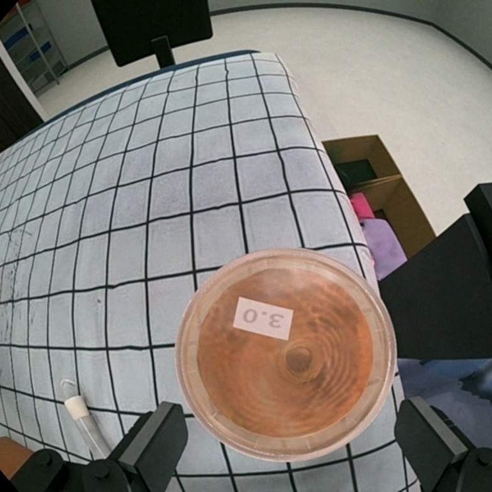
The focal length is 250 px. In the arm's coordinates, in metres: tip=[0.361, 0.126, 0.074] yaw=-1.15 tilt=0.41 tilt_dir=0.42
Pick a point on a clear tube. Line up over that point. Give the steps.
Clear tube: pixel (98, 450)
Spot straight below the gripper: (291, 413)
Gap right in the picture ≈ -0.131 m
Gap up in the picture ≈ -0.061 m
Picture right, in the arm's axes = (cos(yaw), sin(yaw)) = (cos(-1.15), sin(-1.15)) = (0.408, -0.913)
Picture up, in the arm's axes = (-sin(yaw), cos(yaw)) = (0.913, 0.408)
Move = gap right * picture right + gap up * picture up = -0.131 * (0.408, -0.913) + (-0.061) * (0.913, 0.408) = (-0.109, 0.095) m
Target = tip + move = (0.361, 0.126) + (-0.109, 0.095) = (0.252, 0.221) m
Length of the move = sqrt((-0.109)^2 + 0.095^2) = 0.145 m
Lined up before moving (within 0.02 m)? 0.145 >= 0.02, so no
